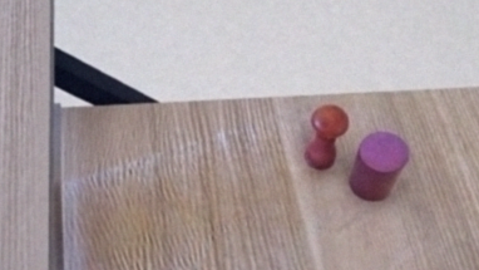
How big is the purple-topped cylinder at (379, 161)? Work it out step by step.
Real span ~ 5.6 cm
Edges: (363, 199), (392, 133)
Span in pixels = sqrt((392 - 363)**2 + (199 - 133)**2) = 72 px
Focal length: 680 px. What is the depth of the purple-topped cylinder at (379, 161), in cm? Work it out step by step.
Distance from the camera = focal length * real span / span in pixels = 680 * 5.6 / 72 = 52.9 cm
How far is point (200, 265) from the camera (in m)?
0.473
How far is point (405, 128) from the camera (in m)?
0.579
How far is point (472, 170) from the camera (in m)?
0.563
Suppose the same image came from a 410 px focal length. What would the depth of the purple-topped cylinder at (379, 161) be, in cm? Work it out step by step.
Distance from the camera = focal length * real span / span in pixels = 410 * 5.6 / 72 = 31.9 cm
